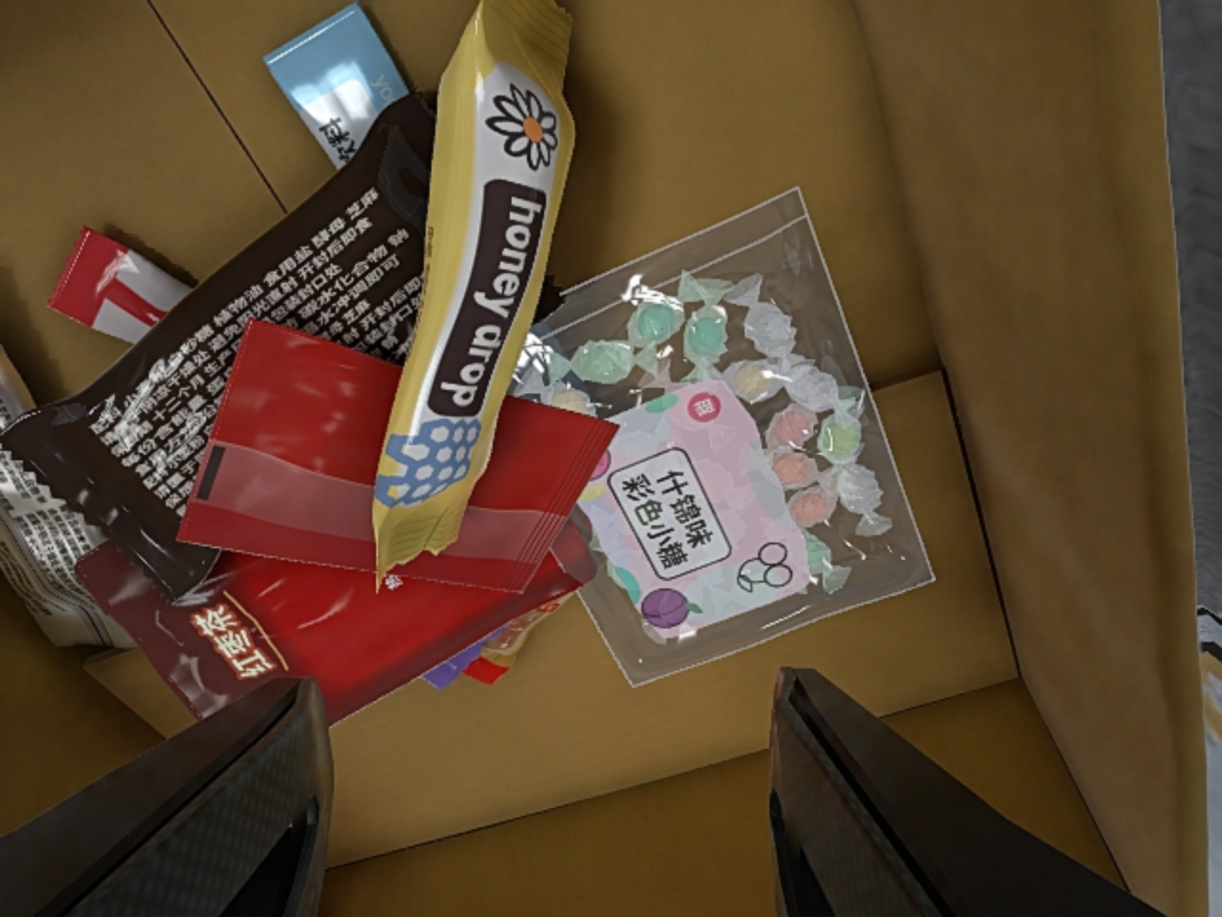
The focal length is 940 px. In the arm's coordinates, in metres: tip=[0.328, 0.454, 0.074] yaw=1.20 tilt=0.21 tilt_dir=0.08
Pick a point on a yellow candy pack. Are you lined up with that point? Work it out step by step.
Yellow candy pack: pixel (503, 85)
Where the gripper would land: (531, 300)
Error right in the picture ≈ -0.003 m
Error up in the picture ≈ 0.038 m
Picture right, in the arm's axes = (cos(yaw), sin(yaw)) = (cos(1.20), sin(1.20)) = (0.362, 0.932)
Picture up, in the arm's axes = (-sin(yaw), cos(yaw)) = (-0.932, 0.362)
Move = error right × picture right + error up × picture up = -0.003 × (0.362, 0.932) + 0.038 × (-0.932, 0.362) = (-0.037, 0.011) m
New position = tip + move = (0.328, 0.454) + (-0.037, 0.011) = (0.291, 0.465) m
Distance to move = √((-0.037)² + 0.011²) = 0.039 m
Lined up (within 0.02 m)? 0.039 ≥ 0.02, so no
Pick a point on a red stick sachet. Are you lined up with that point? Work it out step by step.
Red stick sachet: pixel (117, 308)
Where the gripper would land: (531, 300)
Error right in the picture ≈ -0.093 m
Error up in the picture ≈ -0.016 m
Picture right, in the arm's axes = (cos(yaw), sin(yaw)) = (cos(1.20), sin(1.20)) = (0.362, 0.932)
Picture up, in the arm's axes = (-sin(yaw), cos(yaw)) = (-0.932, 0.362)
Move = error right × picture right + error up × picture up = -0.093 × (0.362, 0.932) + (-0.016) × (-0.932, 0.362) = (-0.019, -0.092) m
New position = tip + move = (0.328, 0.454) + (-0.019, -0.092) = (0.309, 0.362) m
Distance to move = √((-0.019)² + (-0.092)²) = 0.094 m
Lined up (within 0.02 m)? 0.094 ≥ 0.02, so no
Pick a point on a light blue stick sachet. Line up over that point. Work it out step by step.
Light blue stick sachet: pixel (354, 75)
Where the gripper would land: (531, 300)
Error right in the picture ≈ -0.033 m
Error up in the picture ≈ 0.032 m
Picture right, in the arm's axes = (cos(yaw), sin(yaw)) = (cos(1.20), sin(1.20)) = (0.362, 0.932)
Picture up, in the arm's axes = (-sin(yaw), cos(yaw)) = (-0.932, 0.362)
Move = error right × picture right + error up × picture up = -0.033 × (0.362, 0.932) + 0.032 × (-0.932, 0.362) = (-0.042, -0.019) m
New position = tip + move = (0.328, 0.454) + (-0.042, -0.019) = (0.286, 0.435) m
Distance to move = √((-0.042)² + (-0.019)²) = 0.046 m
Lined up to begin with (within 0.02 m)? 0.046 ≥ 0.02, so no
